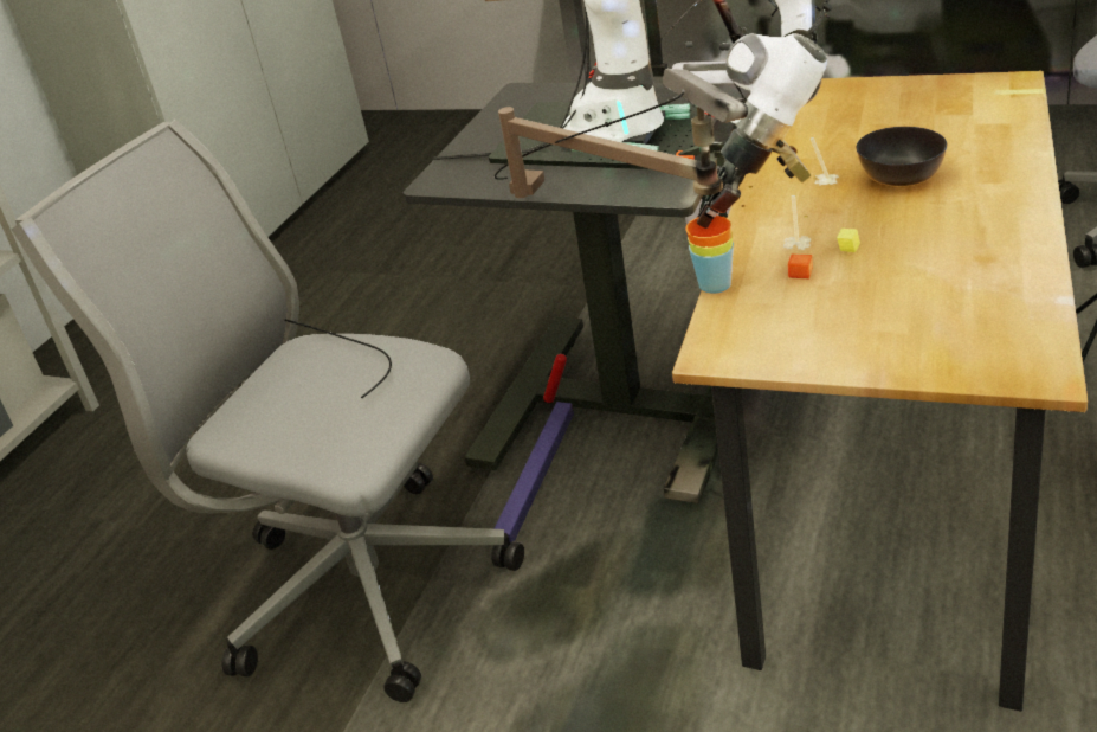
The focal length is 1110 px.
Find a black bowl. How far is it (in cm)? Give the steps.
Position in the image: (924, 149)
Opposite edges: (858, 156), (944, 156)
Apparent span = 944 - 858 = 86 px
Physical span: about 15.7 cm
Distance from the camera = focal length * physical span / apparent span = 1110 * 15.7 / 86 = 202.6 cm
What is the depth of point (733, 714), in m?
2.071
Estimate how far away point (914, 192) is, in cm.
213.6
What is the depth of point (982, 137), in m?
2.277
